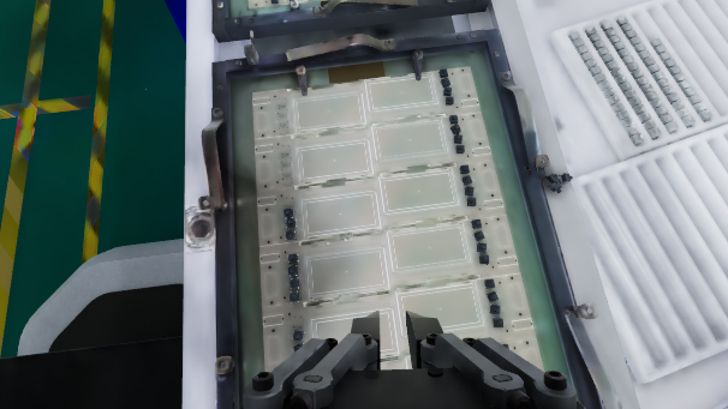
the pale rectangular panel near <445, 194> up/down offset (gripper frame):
Up 2.5 in
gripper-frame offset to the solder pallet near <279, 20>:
Left 3.7 in, up 8.4 in and forward 5.2 in
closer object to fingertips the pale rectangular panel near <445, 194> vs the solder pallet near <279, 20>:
The pale rectangular panel
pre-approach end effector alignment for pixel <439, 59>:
Right 1.8 in and up 7.1 in
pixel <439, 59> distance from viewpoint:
14.1 in
